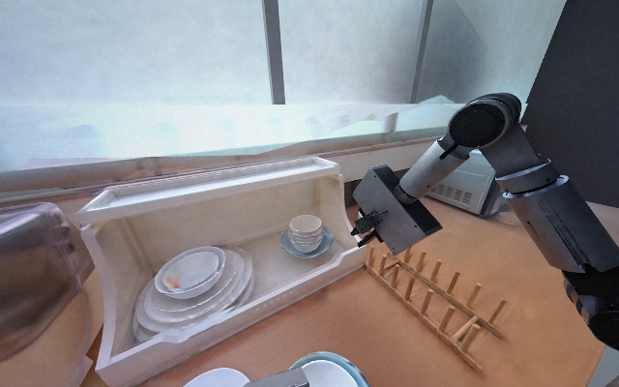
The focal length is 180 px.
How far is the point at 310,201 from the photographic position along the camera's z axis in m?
0.713

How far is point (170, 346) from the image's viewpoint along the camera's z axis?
0.332 metres

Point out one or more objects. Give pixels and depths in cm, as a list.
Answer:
- large white bowl [160, 281]: 40.8 cm
- wooden plate rack [469, 336]: 31.8 cm
- small white bowl [311, 226]: 59.7 cm
- large white plate [249, 269]: 48.5 cm

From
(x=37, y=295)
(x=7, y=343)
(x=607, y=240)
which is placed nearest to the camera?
(x=607, y=240)

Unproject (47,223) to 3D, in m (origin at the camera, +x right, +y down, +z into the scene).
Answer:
(-0.469, 0.053, 0.328)

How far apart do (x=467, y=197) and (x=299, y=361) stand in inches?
35.69

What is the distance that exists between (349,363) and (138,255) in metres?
0.540

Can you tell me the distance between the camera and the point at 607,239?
18.7cm

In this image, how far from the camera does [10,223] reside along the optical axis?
280mm

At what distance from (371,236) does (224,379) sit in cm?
35.9

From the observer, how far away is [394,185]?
12.50 inches

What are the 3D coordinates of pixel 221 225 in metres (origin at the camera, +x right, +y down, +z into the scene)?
(-0.273, 0.101, 0.572)

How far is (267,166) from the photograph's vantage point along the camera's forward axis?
583 millimetres

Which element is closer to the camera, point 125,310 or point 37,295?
point 37,295

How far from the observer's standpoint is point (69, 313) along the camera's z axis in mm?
320

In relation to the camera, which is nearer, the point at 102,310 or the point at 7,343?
the point at 7,343

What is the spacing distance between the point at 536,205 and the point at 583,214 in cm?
3.5

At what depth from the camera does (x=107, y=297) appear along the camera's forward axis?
0.337 meters
